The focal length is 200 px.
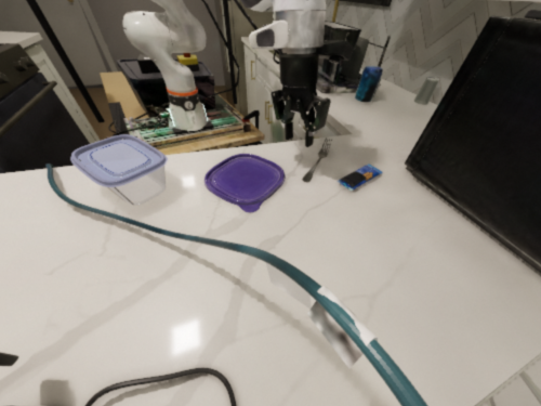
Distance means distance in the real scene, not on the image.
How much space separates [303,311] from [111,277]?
292 mm

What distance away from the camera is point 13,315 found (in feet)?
0.997

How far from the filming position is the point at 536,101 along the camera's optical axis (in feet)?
0.914

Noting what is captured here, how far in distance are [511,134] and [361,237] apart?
31.8 cm

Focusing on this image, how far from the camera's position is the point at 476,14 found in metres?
0.737

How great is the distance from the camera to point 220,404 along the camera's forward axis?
0.233m

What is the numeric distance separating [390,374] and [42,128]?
1790 millimetres

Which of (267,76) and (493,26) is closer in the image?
(493,26)

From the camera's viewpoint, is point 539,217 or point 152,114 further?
point 152,114

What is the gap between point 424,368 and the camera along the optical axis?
0.795ft

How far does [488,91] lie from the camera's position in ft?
1.079

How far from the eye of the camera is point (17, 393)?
0.249 meters

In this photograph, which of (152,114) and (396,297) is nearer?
(396,297)

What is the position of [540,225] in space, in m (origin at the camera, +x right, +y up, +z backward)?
(0.477, -0.040, -0.305)

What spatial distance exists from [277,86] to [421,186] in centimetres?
119.1

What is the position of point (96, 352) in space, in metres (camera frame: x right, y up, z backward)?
(-0.204, -0.180, -0.272)

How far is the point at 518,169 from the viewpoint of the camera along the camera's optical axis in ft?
1.032
